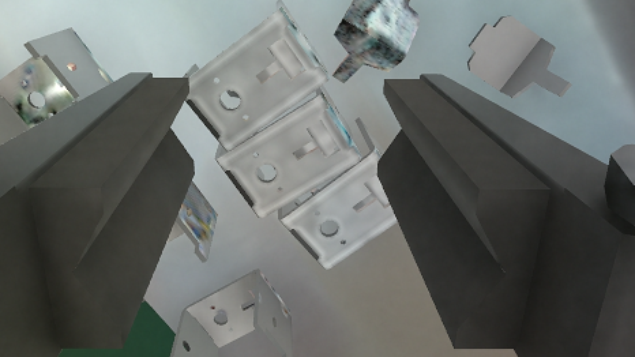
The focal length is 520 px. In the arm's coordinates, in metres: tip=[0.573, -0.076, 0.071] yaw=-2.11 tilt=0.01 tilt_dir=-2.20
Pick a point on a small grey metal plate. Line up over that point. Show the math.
Small grey metal plate: at (521, 68)
Where the gripper would land: (284, 98)
Offset right in the picture: about 0.073 m
Offset up in the picture: about 0.002 m
Picture right, in the arm's axes = (cos(yaw), sin(yaw)) = (cos(-2.11), sin(-2.11)) = (-0.513, -0.858)
Picture up, in the arm's axes = (-sin(yaw), cos(yaw)) = (0.858, -0.513)
Move = offset right * picture right + offset up * picture up = 0.073 * (-0.513, -0.858) + 0.002 * (0.858, -0.513) = (-0.036, -0.064) m
Goal = tip + move = (0.573, -0.076) + (-0.036, -0.064) = (0.537, -0.140) m
Length of the move = sqrt((-0.036)^2 + (-0.064)^2) = 0.073 m
Already lined up (within 0.02 m)? 0.073 >= 0.02, so no
